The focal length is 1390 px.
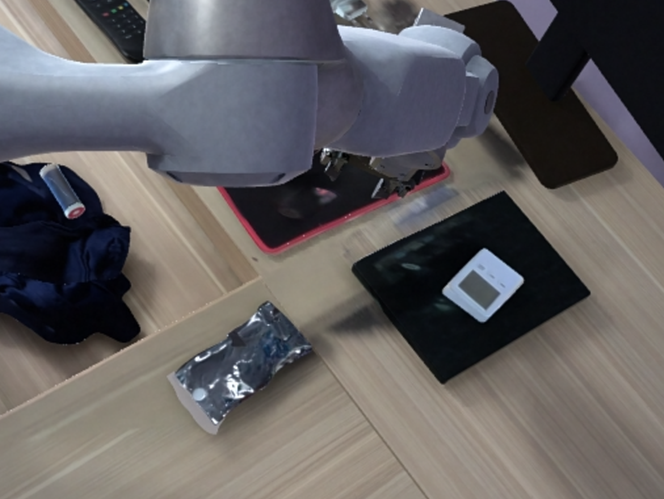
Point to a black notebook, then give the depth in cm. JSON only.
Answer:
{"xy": [547, 290], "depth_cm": 141.8}

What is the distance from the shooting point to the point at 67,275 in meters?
1.36

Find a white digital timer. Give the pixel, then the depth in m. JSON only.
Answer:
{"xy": [474, 279], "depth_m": 1.385}

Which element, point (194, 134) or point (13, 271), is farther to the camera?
point (13, 271)

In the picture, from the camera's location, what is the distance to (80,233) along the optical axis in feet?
4.54

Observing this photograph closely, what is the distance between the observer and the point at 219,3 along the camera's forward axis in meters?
0.69

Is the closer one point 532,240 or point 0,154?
point 0,154

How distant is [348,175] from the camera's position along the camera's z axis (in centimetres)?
144.0

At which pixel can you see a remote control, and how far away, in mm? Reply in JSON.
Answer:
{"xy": [118, 22], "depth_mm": 1432}

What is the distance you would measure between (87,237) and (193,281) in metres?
0.12

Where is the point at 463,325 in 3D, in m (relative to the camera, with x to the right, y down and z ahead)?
(0.130, 0.074, 1.367)

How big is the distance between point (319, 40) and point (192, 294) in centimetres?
71.9

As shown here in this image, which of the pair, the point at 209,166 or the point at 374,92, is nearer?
the point at 209,166

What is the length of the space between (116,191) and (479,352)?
16.29 inches

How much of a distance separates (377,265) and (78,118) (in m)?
0.71

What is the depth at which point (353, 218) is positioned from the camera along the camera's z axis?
1.41 meters

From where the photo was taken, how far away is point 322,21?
0.73m

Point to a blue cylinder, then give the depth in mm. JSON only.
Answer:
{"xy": [74, 202], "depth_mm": 1379}

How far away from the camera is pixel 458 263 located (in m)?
1.41

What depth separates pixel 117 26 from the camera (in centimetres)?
142.8

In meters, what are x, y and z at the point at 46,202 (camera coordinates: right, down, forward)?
(-0.288, -0.047, 1.409)
